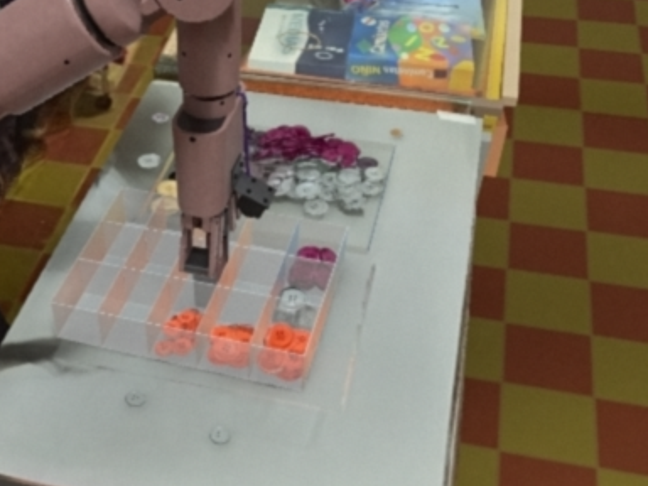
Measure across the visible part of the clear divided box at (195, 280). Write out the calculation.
Physical size ≈ 24.7 cm
Opposite edges: (79, 254), (329, 310)
Apparent size = √((329 - 79)² + (310 - 254)²) = 256 px
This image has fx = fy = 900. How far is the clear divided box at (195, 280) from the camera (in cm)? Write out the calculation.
Distance from the camera = focal length × physical size / apparent size = 900 × 24.7 / 256 = 86.8 cm
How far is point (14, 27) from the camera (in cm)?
61.6
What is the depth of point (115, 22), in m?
0.598
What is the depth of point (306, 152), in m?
0.982
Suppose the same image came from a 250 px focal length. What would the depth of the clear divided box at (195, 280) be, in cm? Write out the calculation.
Distance from the camera = focal length × physical size / apparent size = 250 × 24.7 / 256 = 24.1 cm
